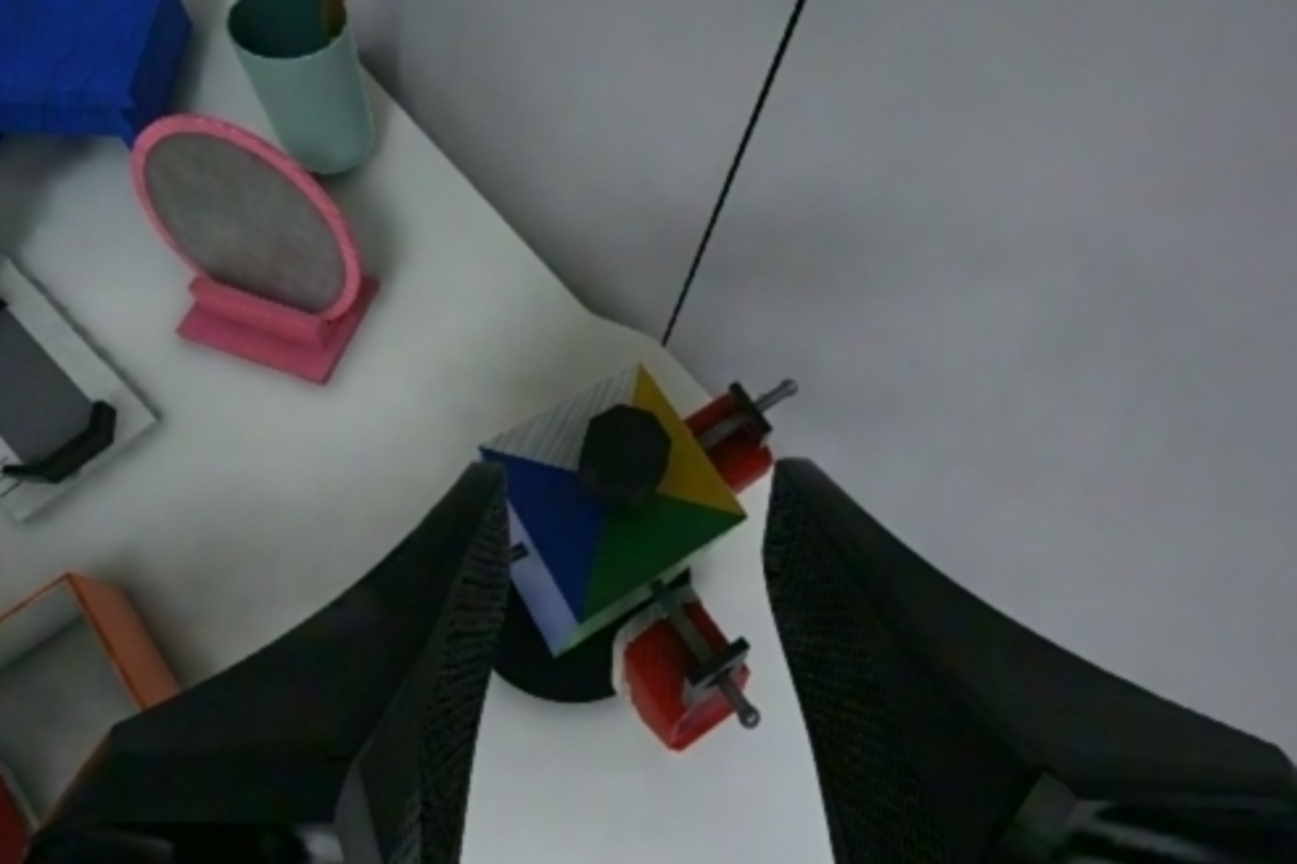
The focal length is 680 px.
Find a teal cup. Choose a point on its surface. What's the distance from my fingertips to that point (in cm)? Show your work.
Where the fingertips would meet: at (643, 502), depth ≈ 12.0 cm
Teal cup: at (315, 122), depth ≈ 44.5 cm
Ahead = object depth - fingertip depth = 44.5 - 12.0 = 32.5 cm
Right of the fingertips ≈ -18.8 cm
Down from the fingertips ≈ -18.8 cm
Distance = √(ahead² + right² + down²) = √(32.5² + (-18.8)² + (-18.8)²) = 42.0 cm
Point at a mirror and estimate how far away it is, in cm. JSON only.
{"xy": [239, 212], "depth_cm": 37.4}
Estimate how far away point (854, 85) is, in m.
0.24
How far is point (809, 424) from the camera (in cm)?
38.0
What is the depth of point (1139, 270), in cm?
20.0
